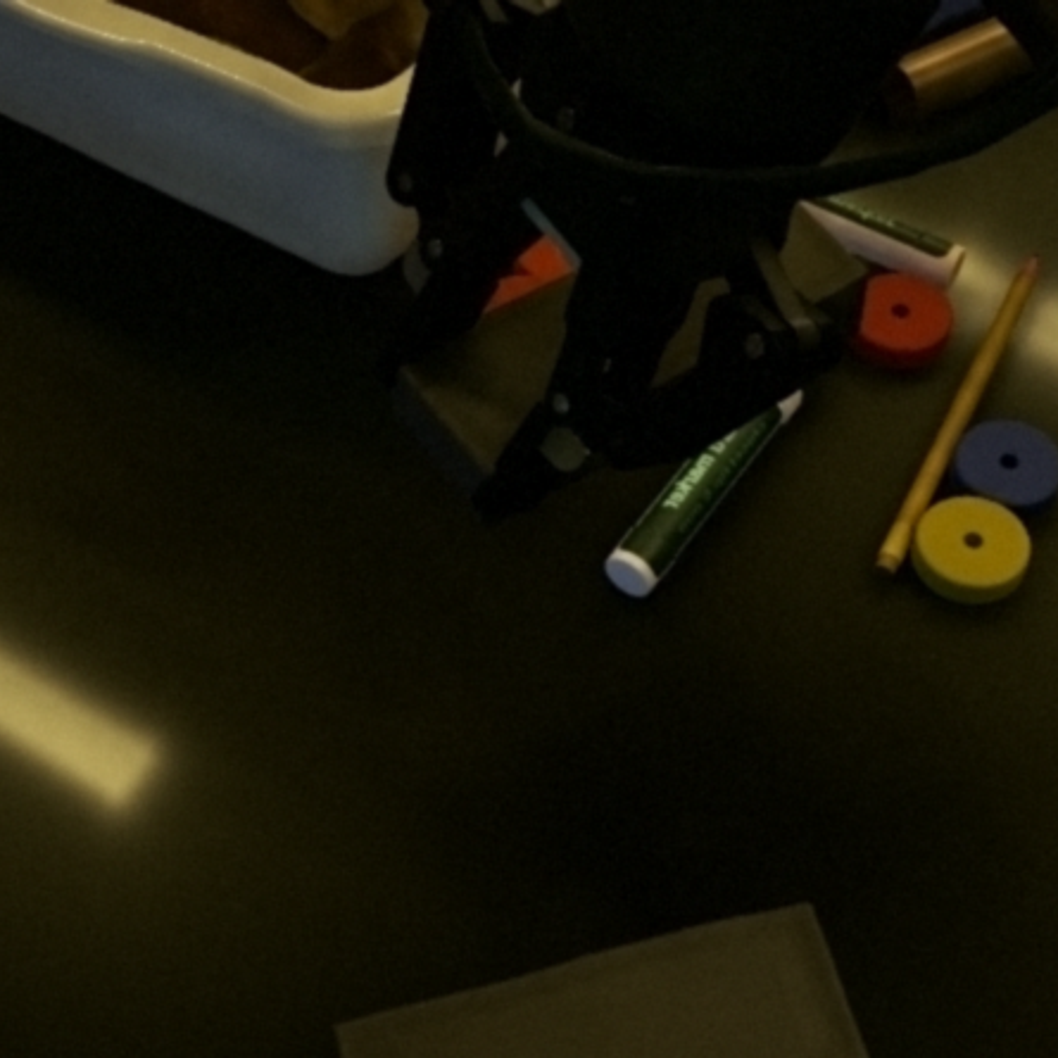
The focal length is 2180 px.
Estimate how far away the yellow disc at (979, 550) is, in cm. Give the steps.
Physical span: about 3.8 cm
Edge pixels: (910, 550), (1028, 550)
Apparent span = 1028 - 910 = 118 px
Depth = focal length * physical span / apparent span = 2180 * 3.8 / 118 = 70.2 cm
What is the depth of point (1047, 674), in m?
0.683
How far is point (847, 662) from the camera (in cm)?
68.6
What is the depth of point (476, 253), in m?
0.562
